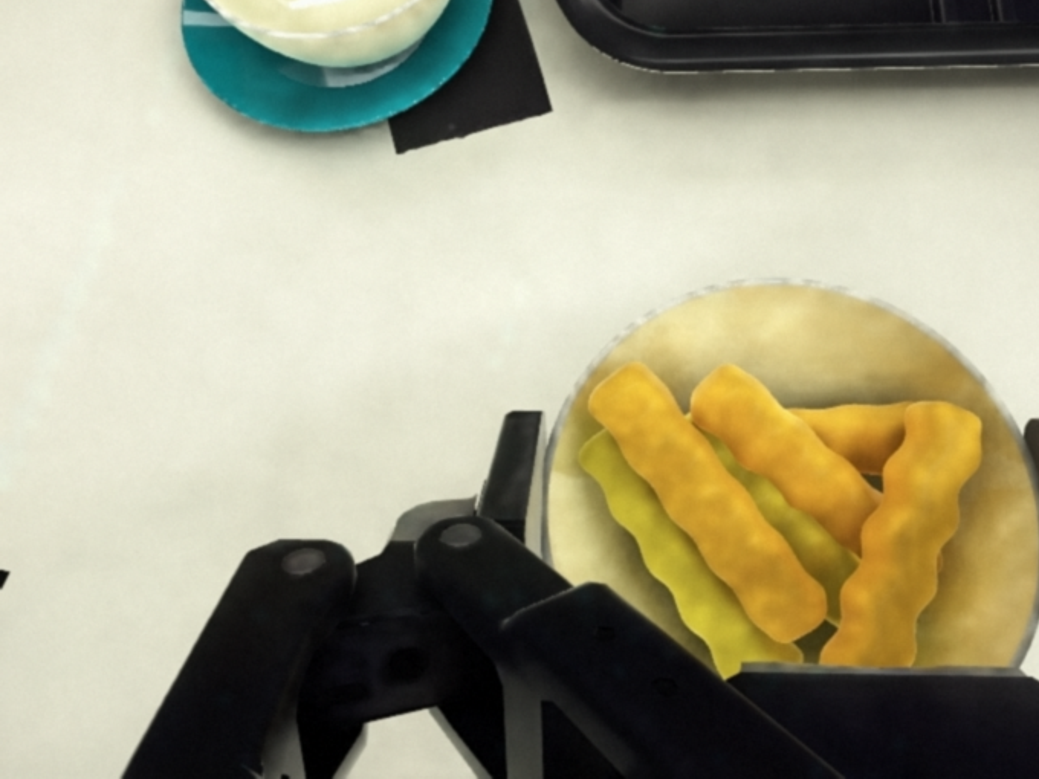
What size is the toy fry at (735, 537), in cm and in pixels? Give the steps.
Actual size ≈ 5.5 cm
Edges: (609, 375), (808, 632)
Size in the image = sqrt((808 - 609)^2 + (632 - 375)^2) = 325 px
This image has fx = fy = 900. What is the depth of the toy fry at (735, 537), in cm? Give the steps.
Distance = focal length * actual size / size in the image = 900 * 5.5 / 325 = 15.2 cm
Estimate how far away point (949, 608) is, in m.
0.159
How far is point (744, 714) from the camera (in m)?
0.078
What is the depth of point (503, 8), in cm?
29.1
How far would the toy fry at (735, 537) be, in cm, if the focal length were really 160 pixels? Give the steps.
Distance = focal length * actual size / size in the image = 160 * 5.5 / 325 = 2.7 cm
